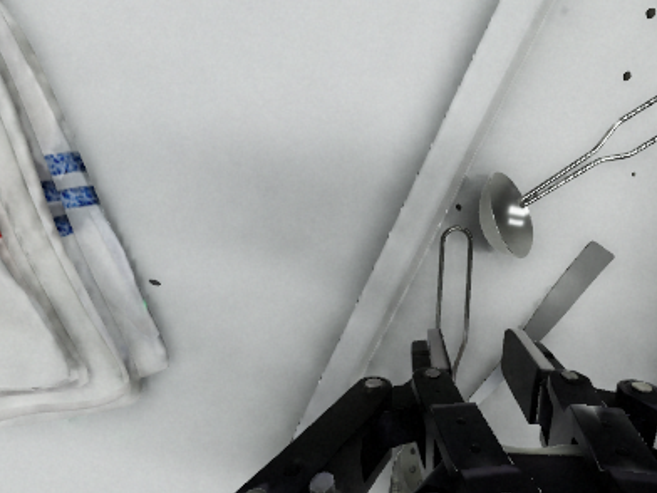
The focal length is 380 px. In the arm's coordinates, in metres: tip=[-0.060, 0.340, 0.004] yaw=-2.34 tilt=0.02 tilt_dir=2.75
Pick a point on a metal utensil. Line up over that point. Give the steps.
Metal utensil: pixel (594, 259)
Going straight down, the gripper lands at: (460, 324)
Gap right in the image ~ 0.059 m
Gap up in the image ~ 0.034 m
Image right, in the arm's axes = (cos(yaw), sin(yaw)) = (cos(-2.34), sin(-2.34)) = (-0.696, -0.718)
Image up, in the arm's axes = (-sin(yaw), cos(yaw)) = (0.718, -0.696)
Move = gap right * image right + gap up * image up = 0.059 * (-0.696, -0.718) + 0.034 * (0.718, -0.696) = (-0.017, -0.066) m
New position = tip + move = (-0.060, 0.340) + (-0.017, -0.066) = (-0.077, 0.274) m
Distance to move = sqrt((-0.017)**2 + (-0.066)**2) = 0.068 m
Lined up to begin with (within 0.02 m)? 0.068 >= 0.02, so no
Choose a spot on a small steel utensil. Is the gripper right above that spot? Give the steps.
Small steel utensil: pixel (508, 208)
Going straight down, the gripper lands at: (460, 324)
Gap right in the image ~ 0.018 m
Gap up in the image ~ 0.056 m
Image right, in the arm's axes = (cos(yaw), sin(yaw)) = (cos(-2.34), sin(-2.34)) = (-0.696, -0.718)
Image up, in the arm's axes = (-sin(yaw), cos(yaw)) = (0.718, -0.696)
Move = gap right * image right + gap up * image up = 0.018 * (-0.696, -0.718) + 0.056 * (0.718, -0.696) = (0.028, -0.052) m
New position = tip + move = (-0.060, 0.340) + (0.028, -0.052) = (-0.032, 0.288) m
Distance to move = sqrt(0.028**2 + (-0.052)**2) = 0.059 m
Lined up (within 0.02 m)? 0.059 >= 0.02, so no
